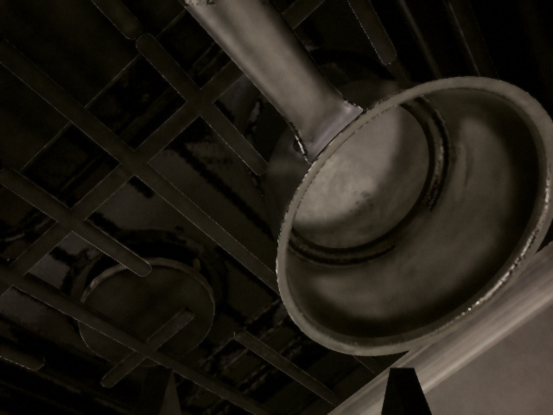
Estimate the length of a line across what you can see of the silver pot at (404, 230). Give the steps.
Actual span: about 12.9 cm
Opposite edges: (264, 185), (528, 94)
Span in the image = sqrt((528 - 264)^2 + (185 - 94)^2) = 279 px
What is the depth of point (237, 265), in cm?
34.1
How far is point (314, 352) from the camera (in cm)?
37.6
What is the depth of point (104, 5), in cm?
17.6
